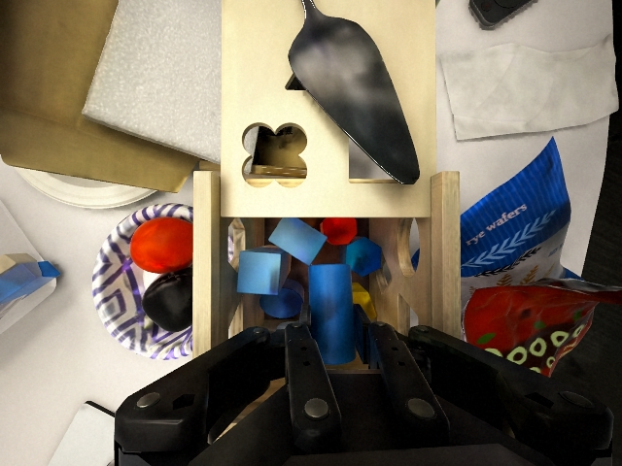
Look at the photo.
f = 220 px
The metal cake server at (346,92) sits 12 cm from the camera.
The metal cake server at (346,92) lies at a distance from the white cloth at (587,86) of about 36 cm.
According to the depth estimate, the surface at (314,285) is 14 cm from the camera.
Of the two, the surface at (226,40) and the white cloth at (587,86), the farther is the white cloth at (587,86).
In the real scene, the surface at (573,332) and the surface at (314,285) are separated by 22 cm, point to point.
